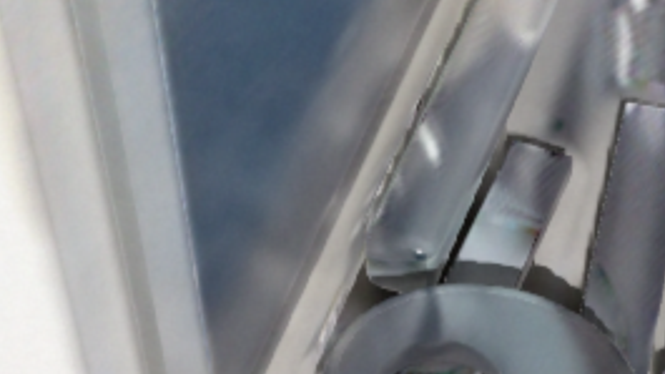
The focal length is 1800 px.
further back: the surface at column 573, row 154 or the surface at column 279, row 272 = surface at column 573, row 154
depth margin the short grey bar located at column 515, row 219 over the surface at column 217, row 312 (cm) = 9.4
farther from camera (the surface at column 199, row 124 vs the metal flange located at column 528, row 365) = metal flange located at column 528, row 365
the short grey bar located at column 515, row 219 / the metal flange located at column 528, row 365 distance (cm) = 5.5
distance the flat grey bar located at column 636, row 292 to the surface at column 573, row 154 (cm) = 5.1
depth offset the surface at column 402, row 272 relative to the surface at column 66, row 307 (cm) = 14.8
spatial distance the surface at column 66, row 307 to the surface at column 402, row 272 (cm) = 15.9
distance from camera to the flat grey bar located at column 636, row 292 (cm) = 42.7
